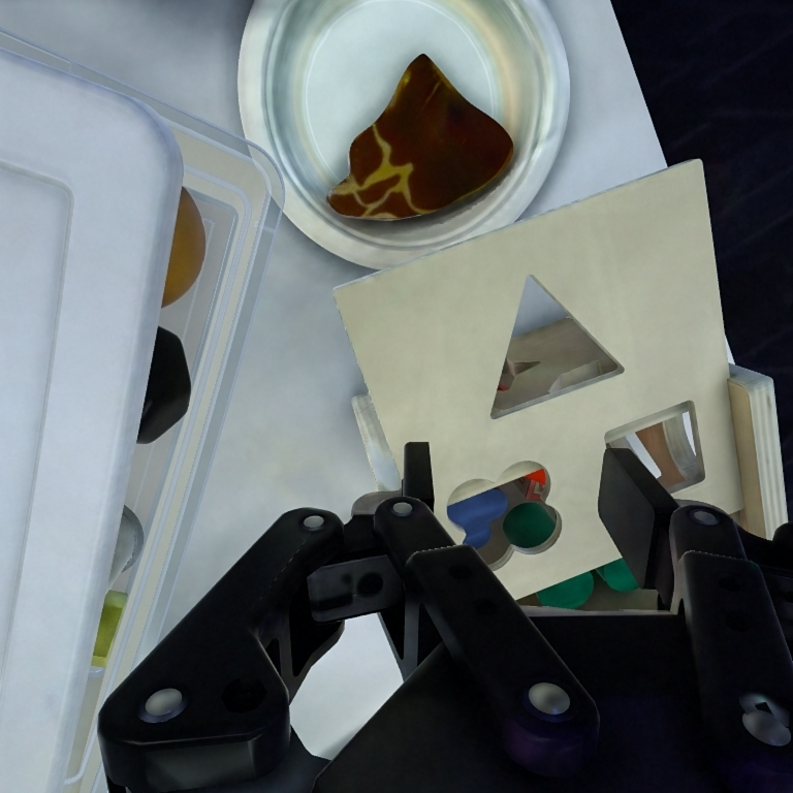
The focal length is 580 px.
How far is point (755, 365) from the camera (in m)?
1.239
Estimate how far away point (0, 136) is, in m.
0.147
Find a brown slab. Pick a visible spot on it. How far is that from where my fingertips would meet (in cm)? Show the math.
Where the fingertips would meet: at (511, 471), depth ≈ 17.1 cm
Brown slab: at (419, 169), depth ≈ 27.7 cm
Ahead = object depth - fingertip depth = 27.7 - 17.1 = 10.6 cm
Right of the fingertips ≈ -2.3 cm
Down from the fingertips ≈ -12.9 cm
Straight-line distance = √(ahead² + right² + down²) = √(10.6² + (-2.3)² + (-12.9)²) = 16.9 cm
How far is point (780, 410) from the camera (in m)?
1.285
